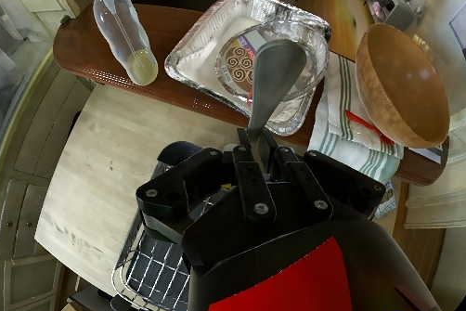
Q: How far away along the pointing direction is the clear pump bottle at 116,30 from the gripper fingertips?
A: About 127mm
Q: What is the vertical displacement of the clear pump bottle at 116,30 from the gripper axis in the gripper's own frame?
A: Up: 110mm
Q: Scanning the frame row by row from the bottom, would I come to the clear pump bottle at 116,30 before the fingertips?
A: No
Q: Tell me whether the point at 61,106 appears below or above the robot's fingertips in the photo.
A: Above
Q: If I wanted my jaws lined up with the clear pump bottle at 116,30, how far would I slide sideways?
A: Left: 174mm
